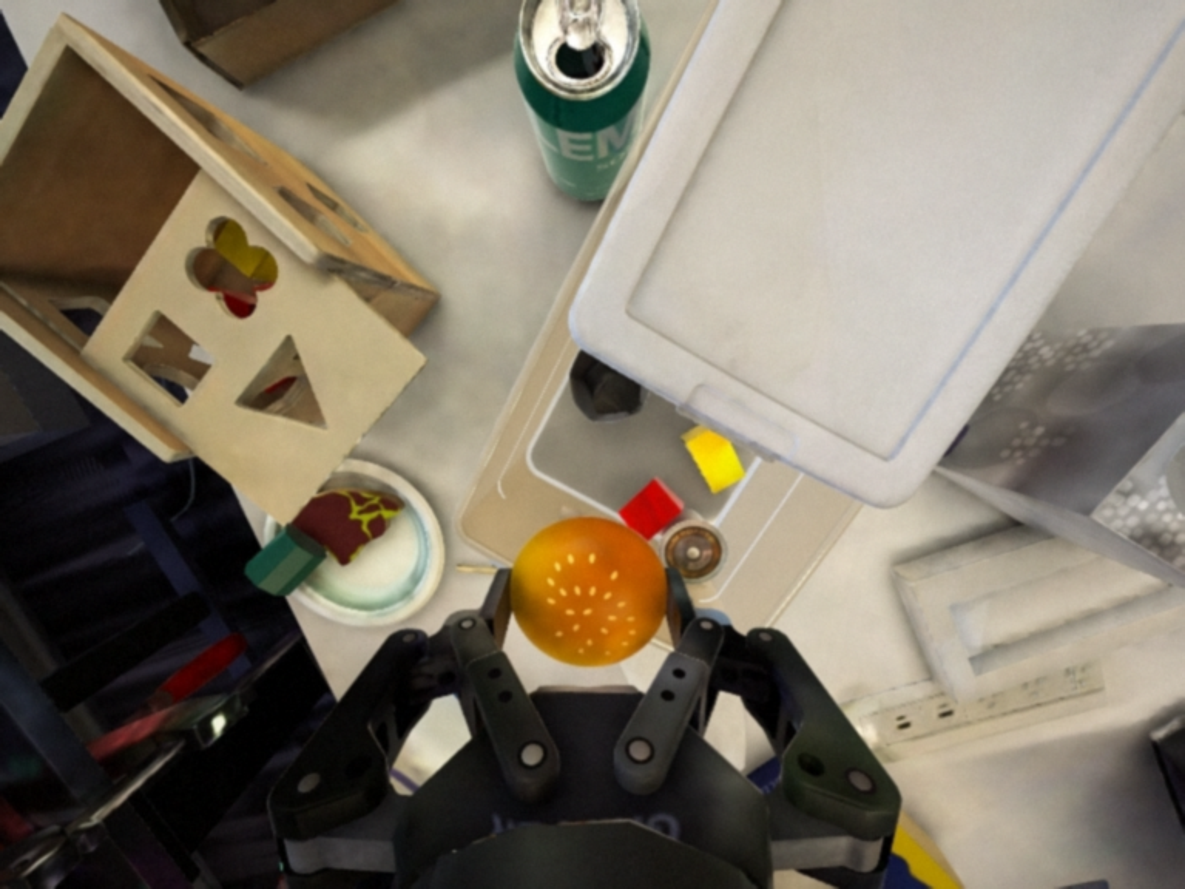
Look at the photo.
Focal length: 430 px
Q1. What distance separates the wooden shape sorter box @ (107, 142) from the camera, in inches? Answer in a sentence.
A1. The camera sees the wooden shape sorter box @ (107, 142) at a depth of 8.4 inches.

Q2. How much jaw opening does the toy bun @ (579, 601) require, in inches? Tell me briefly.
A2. The toy bun @ (579, 601) has a width of 2.6 inches.

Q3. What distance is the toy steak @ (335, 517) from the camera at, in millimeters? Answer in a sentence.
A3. Looking through the camera, the toy steak @ (335, 517) is about 355 millimeters away.

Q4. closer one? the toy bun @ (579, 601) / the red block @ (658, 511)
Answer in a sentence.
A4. Of the toy bun @ (579, 601) and the red block @ (658, 511), the lower depth value goes to the toy bun.

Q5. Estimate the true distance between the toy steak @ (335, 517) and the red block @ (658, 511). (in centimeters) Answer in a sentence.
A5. From the toy steak @ (335, 517) to the red block @ (658, 511) it is 26.5 centimeters.

